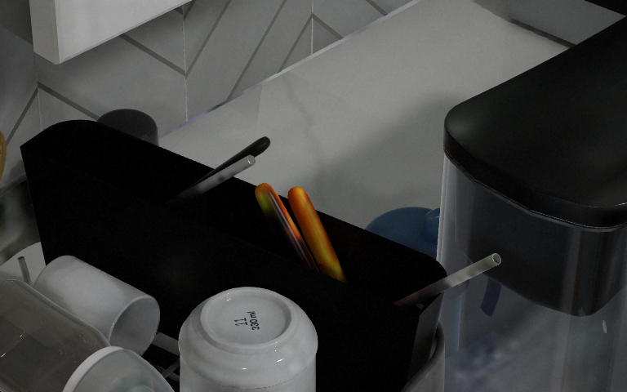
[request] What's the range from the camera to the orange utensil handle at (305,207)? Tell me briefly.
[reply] I'd say 1057mm.
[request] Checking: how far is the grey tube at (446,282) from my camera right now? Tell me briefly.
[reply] Approximately 988mm.
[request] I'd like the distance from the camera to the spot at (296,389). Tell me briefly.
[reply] Close to 1002mm.
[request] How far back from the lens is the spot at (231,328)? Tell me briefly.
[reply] Looks like 1002mm.
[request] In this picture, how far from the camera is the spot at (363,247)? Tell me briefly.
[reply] Approximately 1058mm.
